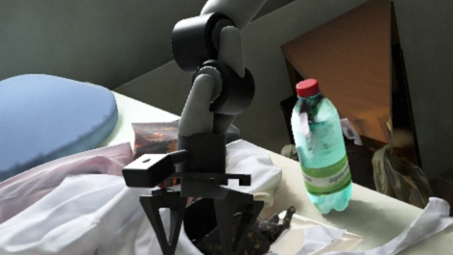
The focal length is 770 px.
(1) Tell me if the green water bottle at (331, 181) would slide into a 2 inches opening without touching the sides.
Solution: no
